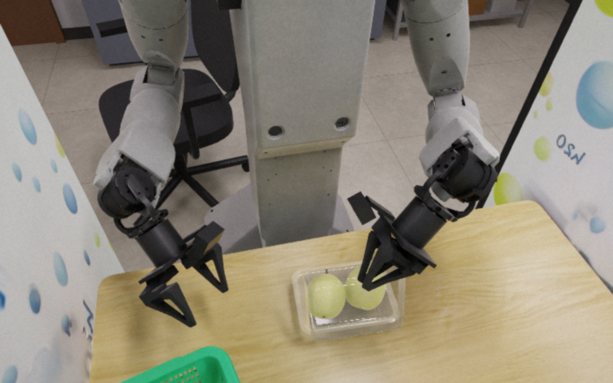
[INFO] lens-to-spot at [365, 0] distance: 62.2 cm.
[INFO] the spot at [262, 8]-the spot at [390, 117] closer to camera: The spot at [262, 8].
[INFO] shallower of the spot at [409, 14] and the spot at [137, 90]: The spot at [409, 14].
